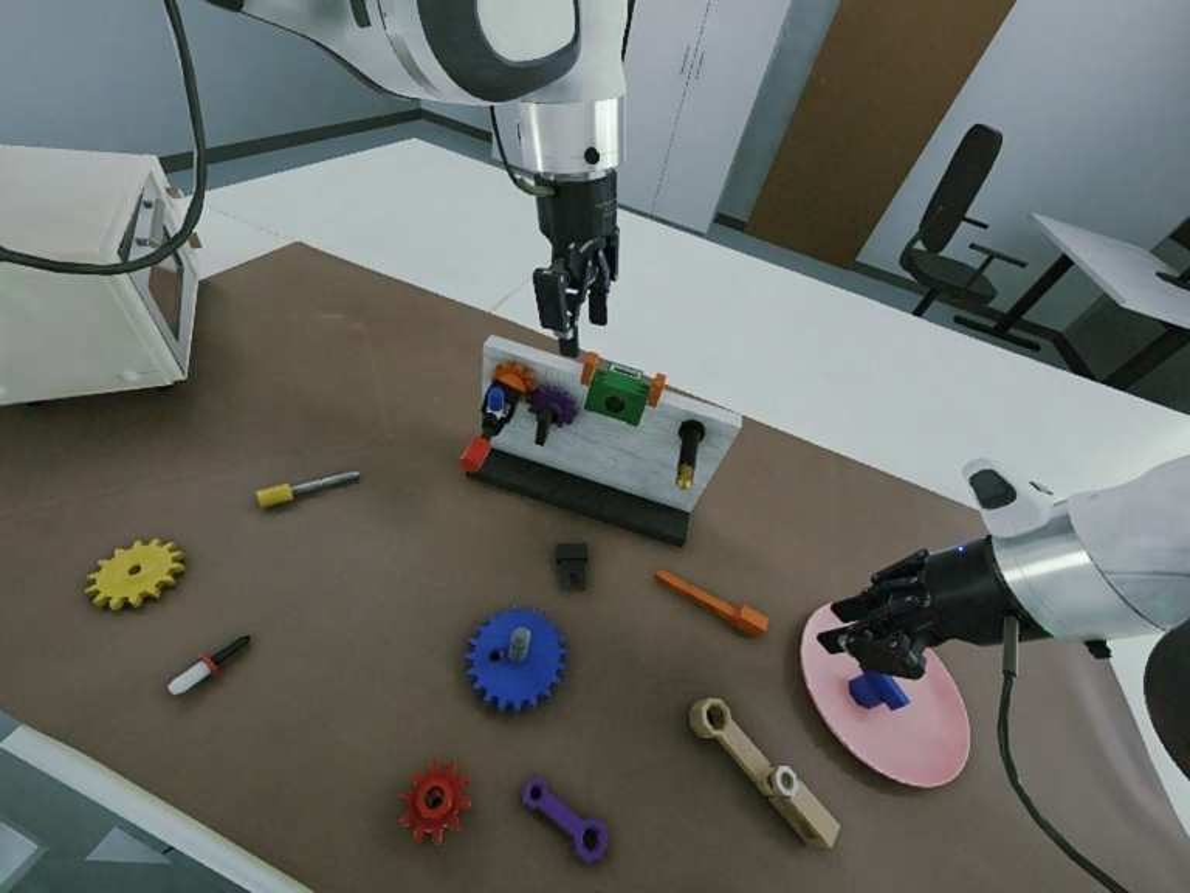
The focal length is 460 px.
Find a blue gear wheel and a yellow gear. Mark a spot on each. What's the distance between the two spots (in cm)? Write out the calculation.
Blue gear wheel: pixel (539, 661), depth ~ 48.1 cm
Yellow gear: pixel (151, 563), depth ~ 48.1 cm
Gap in the image plane ~ 42.2 cm
Depth gap = 48.1 - 48.1 = 0.0 cm
Total distance = sqrt(gap in the image plane**2 + depth gap**2) = sqrt(42.2**2 + 0.0**2) = 42.2 cm
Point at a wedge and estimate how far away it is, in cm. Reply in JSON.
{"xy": [746, 614], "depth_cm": 56.2}
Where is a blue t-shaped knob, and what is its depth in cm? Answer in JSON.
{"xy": [870, 687], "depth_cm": 52.2}
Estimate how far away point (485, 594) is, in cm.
54.3
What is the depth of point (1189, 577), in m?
0.244
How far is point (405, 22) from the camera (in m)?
0.262
